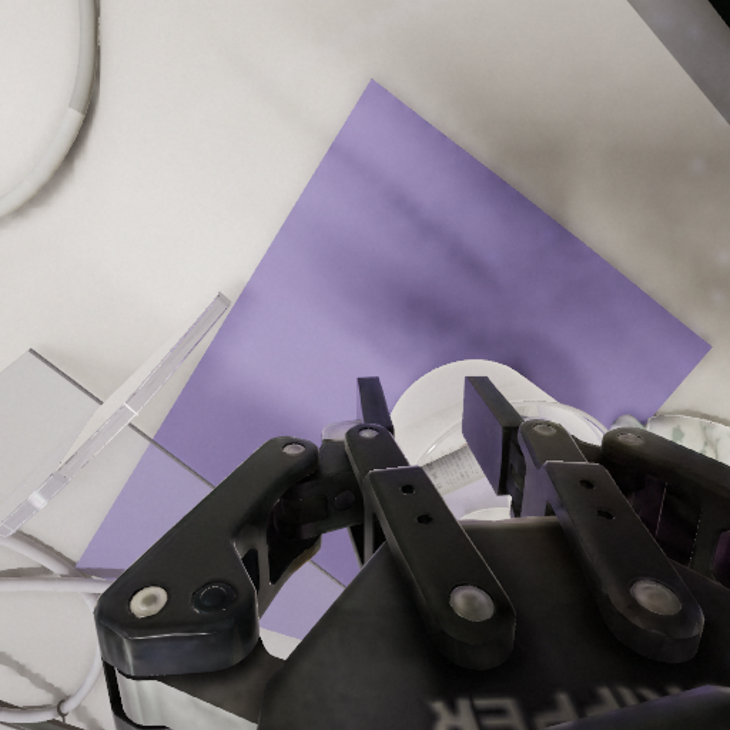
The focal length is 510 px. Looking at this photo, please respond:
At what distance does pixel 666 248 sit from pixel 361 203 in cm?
17.8

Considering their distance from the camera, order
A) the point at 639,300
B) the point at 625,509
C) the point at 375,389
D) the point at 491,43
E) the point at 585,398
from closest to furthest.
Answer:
the point at 625,509, the point at 375,389, the point at 491,43, the point at 639,300, the point at 585,398

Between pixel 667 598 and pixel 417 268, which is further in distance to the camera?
pixel 417 268

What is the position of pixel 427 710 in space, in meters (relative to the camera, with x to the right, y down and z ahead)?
(0.007, 0.042, 0.065)

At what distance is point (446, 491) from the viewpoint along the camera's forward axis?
0.301 meters

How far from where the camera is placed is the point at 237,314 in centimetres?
26.4

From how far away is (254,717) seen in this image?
0.070 m

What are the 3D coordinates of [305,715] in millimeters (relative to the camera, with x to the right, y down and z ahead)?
(-7, 43, 64)

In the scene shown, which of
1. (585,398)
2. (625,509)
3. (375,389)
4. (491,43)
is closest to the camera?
(625,509)

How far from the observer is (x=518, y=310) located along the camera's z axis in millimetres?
291

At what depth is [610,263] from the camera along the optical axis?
0.293 meters

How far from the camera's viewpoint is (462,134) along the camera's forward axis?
0.828ft

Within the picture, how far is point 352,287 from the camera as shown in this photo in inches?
10.61

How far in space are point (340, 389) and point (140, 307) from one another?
0.382 feet

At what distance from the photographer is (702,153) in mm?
278

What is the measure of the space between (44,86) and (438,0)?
182mm

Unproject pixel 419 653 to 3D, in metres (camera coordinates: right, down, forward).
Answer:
(0.007, 0.039, 0.072)

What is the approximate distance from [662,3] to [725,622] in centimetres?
28.7

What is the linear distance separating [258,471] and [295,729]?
0.053 metres

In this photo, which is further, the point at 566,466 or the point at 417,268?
the point at 417,268

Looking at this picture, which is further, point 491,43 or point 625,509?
point 491,43

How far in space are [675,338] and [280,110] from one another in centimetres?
26.2

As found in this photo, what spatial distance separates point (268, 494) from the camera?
4.04 inches
